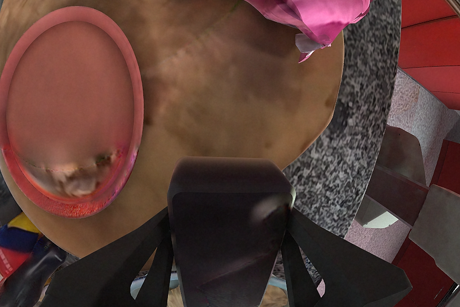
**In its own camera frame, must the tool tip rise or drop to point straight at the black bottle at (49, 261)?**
Down.

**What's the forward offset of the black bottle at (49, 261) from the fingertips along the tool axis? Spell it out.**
Three centimetres.

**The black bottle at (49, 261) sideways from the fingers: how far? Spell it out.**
Left by thirty centimetres.

